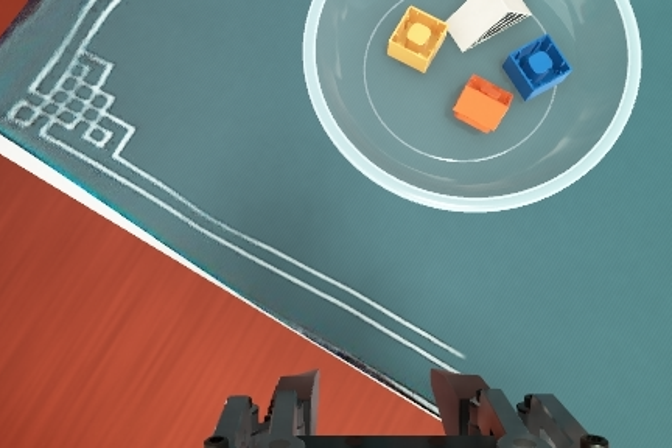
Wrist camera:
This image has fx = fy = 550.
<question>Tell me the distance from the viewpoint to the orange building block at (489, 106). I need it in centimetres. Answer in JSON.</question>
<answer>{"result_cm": 37.0}</answer>
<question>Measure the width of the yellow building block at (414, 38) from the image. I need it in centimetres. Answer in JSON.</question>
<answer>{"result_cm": 3.4}</answer>
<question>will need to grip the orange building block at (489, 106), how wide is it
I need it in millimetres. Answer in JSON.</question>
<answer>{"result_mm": 32}</answer>
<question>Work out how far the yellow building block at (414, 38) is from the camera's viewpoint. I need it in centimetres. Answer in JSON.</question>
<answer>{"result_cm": 39.1}</answer>
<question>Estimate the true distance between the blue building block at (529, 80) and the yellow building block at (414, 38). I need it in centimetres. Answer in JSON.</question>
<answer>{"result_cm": 8.5}</answer>
